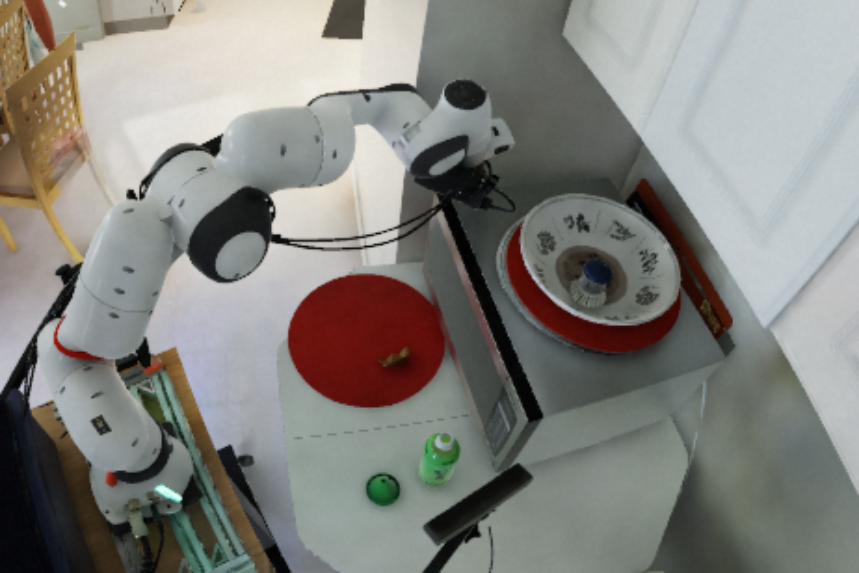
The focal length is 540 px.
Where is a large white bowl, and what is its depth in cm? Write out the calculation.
Pixel: (581, 224)
Edges: (524, 222), (676, 299)
Span in pixels = sqrt((676 - 524)^2 + (299 - 222)^2) = 170 px
Physical span: about 32.9 cm
Depth = focal length * physical span / span in pixels = 540 * 32.9 / 170 = 104.5 cm
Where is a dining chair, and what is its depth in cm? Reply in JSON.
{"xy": [49, 144], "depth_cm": 154.5}
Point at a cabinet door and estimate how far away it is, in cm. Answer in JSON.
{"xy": [835, 93], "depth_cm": 43.3}
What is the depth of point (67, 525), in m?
0.649
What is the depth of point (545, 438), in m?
0.945
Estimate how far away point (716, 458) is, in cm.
108.4
